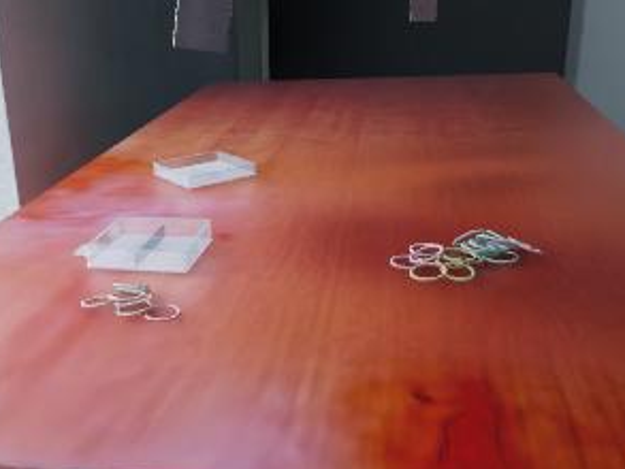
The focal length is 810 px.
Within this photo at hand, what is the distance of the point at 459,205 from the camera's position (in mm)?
610

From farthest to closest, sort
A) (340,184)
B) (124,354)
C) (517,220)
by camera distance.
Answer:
(340,184) → (517,220) → (124,354)

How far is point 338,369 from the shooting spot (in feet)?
1.213

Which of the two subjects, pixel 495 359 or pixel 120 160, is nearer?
pixel 495 359

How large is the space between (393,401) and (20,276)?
0.257 metres

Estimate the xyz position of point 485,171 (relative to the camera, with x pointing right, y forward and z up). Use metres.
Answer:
(0.139, 0.701, 0.051)

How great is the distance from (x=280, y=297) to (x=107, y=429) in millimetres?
153

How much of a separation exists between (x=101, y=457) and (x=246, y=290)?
17.3 cm

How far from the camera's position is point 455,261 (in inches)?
19.06

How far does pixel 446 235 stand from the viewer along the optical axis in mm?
547

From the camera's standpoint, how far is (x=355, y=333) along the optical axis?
1.332 ft

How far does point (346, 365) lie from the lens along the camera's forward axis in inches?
14.72

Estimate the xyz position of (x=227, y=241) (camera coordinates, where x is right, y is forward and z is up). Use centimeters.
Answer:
(-5.7, 53.9, -0.5)

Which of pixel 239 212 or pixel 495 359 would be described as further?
pixel 239 212

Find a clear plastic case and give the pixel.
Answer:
(137, 246)

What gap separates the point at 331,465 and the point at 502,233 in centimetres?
28.8

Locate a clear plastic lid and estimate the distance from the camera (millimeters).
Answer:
[190,167], 731 millimeters

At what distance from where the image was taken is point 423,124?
2.933 feet

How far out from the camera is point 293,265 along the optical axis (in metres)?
0.496
